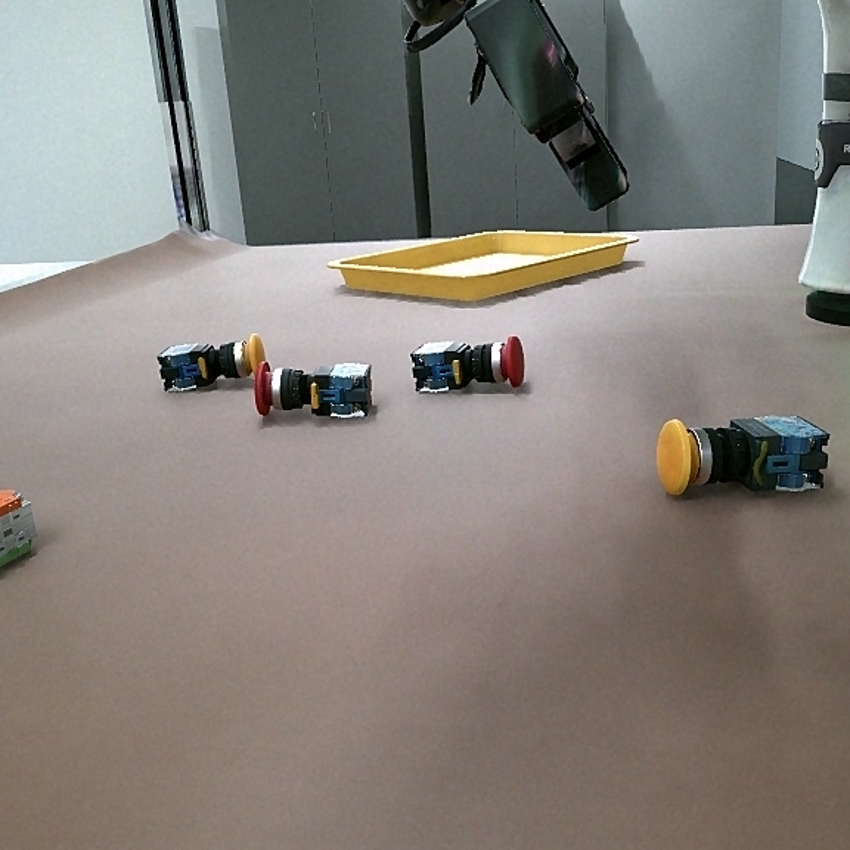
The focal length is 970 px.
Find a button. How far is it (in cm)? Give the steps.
Location: (787, 443)
Endpoints: (656, 456), (824, 452)
Size in the image = sqrt((824 - 656)^2 + (456 - 452)^2) = 168 px
Actual size ≈ 8.4 cm
Distance = focal length * actual size / size in the image = 970 * 8.4 / 168 = 48.5 cm
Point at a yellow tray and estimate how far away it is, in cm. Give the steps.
Location: (468, 256)
Endpoints: (358, 289), (637, 236)
Size in the image = sqrt((637 - 358)^2 + (289 - 236)^2) = 284 px
Actual size ≈ 36.1 cm
Distance = focal length * actual size / size in the image = 970 * 36.1 / 284 = 123.3 cm
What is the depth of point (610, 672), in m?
0.346
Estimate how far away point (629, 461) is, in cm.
55.0
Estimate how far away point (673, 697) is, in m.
0.329
